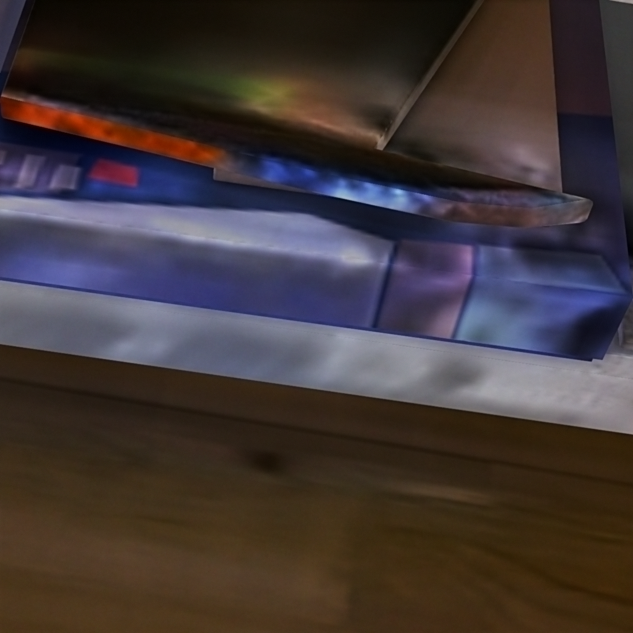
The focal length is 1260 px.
> Which is farther from the spot the photo was taken from, the spot at pixel (435, 609) or the spot at pixel (132, 195)?
A) the spot at pixel (132, 195)
B) the spot at pixel (435, 609)
B
> nearer the camera? the spot at pixel (13, 591) or the spot at pixel (394, 177)
A) the spot at pixel (394, 177)
B) the spot at pixel (13, 591)
A
> Relative to the camera, is the spot at pixel (400, 25) nearer than the spot at pixel (106, 503)?
A) Yes
B) No
A
> Can you measure the spot at pixel (13, 591) to the spot at pixel (394, 177)?
A) 18.5 inches
B) 10.9 inches
B
> Give me the range from the camera to the spot at pixel (420, 273).
A) 11.9 inches
B) 19.9 inches
B
> Based on this photo, what's the distance between the spot at pixel (420, 273) and the spot at pixel (435, 609)?
A) 4.6 inches
B) 7.8 inches
B
> how far is the spot at pixel (400, 25) from the spot at pixel (106, 503) in real life
A) 6.8 inches
B) 28.1 inches
C) 17.5 inches
D) 10.9 inches
D
